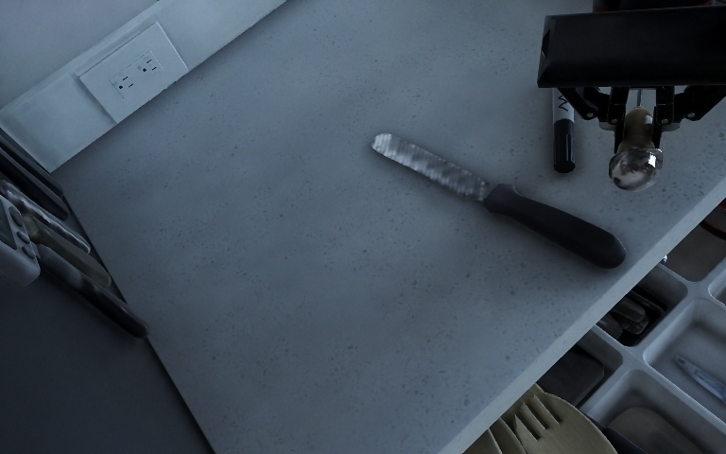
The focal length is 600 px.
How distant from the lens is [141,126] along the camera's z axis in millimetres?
817

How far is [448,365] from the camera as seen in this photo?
1.634 feet

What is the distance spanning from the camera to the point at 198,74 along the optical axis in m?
0.847

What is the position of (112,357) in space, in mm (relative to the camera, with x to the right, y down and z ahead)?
(-199, 104, 482)

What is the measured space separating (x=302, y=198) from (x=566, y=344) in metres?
0.307

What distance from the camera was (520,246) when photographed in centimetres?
54.2

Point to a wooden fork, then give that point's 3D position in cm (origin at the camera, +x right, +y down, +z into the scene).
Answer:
(583, 433), at (19.3, 18.1, 53.0)

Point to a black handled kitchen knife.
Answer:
(502,201)

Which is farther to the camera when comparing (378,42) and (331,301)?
(378,42)

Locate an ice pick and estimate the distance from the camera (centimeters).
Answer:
[641, 161], 46.6 centimeters

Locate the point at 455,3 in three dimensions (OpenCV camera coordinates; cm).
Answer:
(11.7, -28.5, 77.0)

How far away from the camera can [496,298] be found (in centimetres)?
52.0

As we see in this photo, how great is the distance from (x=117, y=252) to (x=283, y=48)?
0.347 meters

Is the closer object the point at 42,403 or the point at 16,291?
the point at 42,403

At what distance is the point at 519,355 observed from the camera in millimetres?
486

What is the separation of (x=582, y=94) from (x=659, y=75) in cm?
14.5

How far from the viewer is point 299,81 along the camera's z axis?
2.531 ft

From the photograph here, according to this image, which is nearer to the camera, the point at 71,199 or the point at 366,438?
the point at 366,438

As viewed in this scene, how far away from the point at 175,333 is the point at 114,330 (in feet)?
0.226

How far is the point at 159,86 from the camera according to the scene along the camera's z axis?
0.838m
